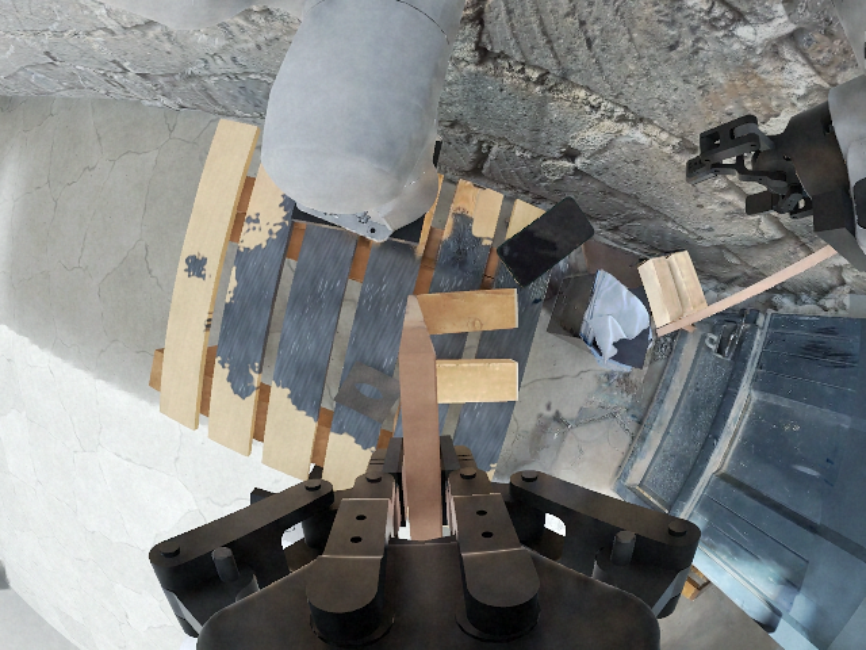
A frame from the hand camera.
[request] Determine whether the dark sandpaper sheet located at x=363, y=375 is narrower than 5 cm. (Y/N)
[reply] N
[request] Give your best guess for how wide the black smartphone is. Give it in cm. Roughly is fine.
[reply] 8 cm
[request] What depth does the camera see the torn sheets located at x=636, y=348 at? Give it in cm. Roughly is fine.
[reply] 81 cm
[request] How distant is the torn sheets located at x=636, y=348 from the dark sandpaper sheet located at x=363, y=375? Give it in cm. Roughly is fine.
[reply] 65 cm
